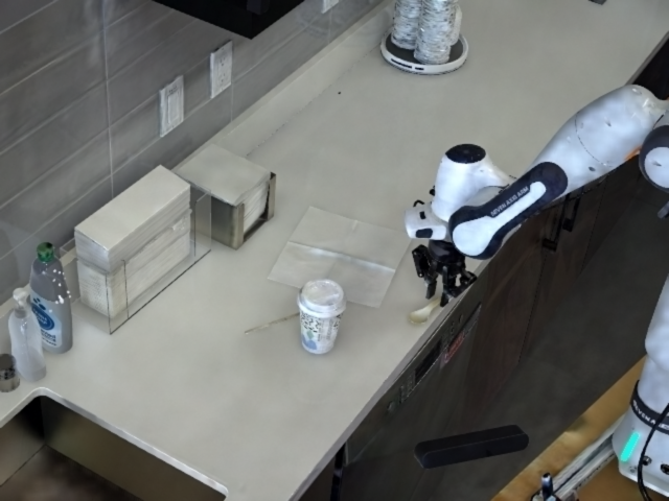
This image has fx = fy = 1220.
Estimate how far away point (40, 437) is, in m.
2.23
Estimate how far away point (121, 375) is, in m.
2.17
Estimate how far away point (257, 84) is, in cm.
265.4
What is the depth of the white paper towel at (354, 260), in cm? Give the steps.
Actual size ≈ 22.9 cm
Edge pixels: (287, 242), (395, 272)
Size in the image = sqrt((395 - 287)^2 + (272 - 242)^2) = 112 px
Distance from the camera = focal length * actual size / size in the image = 1220 * 22.9 / 112 = 249.4 cm
